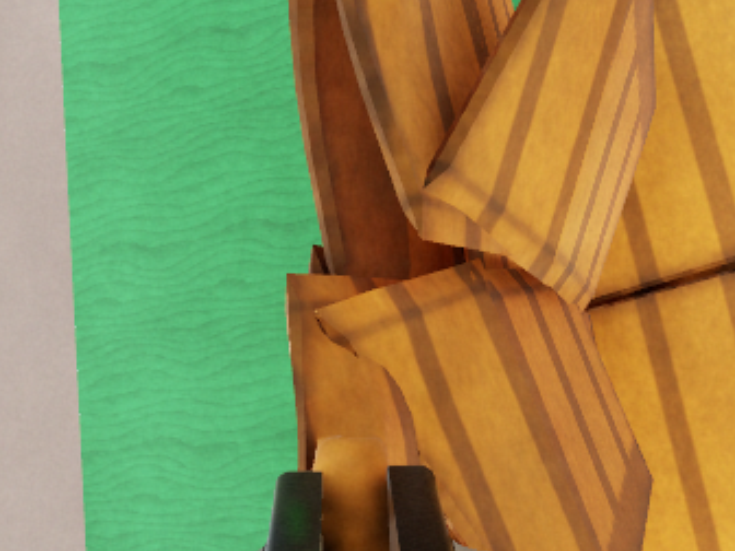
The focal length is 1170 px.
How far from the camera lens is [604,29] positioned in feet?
0.77

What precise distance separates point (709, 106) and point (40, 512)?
1.294 ft

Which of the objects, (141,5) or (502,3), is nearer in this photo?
(502,3)

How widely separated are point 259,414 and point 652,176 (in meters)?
0.17

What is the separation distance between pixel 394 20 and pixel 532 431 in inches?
3.19

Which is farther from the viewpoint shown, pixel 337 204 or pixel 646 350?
pixel 646 350

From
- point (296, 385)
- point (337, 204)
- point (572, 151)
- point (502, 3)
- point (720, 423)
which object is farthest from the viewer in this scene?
point (720, 423)

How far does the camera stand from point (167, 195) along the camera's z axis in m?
0.46

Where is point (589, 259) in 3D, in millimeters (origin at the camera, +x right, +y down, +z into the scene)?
(53, -4, 281)

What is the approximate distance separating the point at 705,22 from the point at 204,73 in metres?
0.20

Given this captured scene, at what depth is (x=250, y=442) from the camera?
43.2 centimetres

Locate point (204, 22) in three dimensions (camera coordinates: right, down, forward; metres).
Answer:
(-0.065, -0.100, 0.462)

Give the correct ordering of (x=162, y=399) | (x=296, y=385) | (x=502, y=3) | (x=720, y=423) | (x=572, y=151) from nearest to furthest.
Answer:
(x=296, y=385) → (x=572, y=151) → (x=502, y=3) → (x=720, y=423) → (x=162, y=399)

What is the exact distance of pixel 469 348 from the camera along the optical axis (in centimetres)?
21.6

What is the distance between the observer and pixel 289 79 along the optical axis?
1.439ft

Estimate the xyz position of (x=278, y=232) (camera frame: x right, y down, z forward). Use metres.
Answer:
(-0.033, -0.016, 0.435)

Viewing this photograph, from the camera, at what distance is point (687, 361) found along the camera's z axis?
346mm

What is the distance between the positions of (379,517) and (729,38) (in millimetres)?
245

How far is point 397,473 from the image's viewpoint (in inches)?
6.03

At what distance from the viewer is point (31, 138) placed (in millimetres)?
611

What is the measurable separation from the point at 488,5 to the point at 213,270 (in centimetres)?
20.7

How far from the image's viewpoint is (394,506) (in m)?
0.14

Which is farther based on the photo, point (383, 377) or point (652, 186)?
point (652, 186)
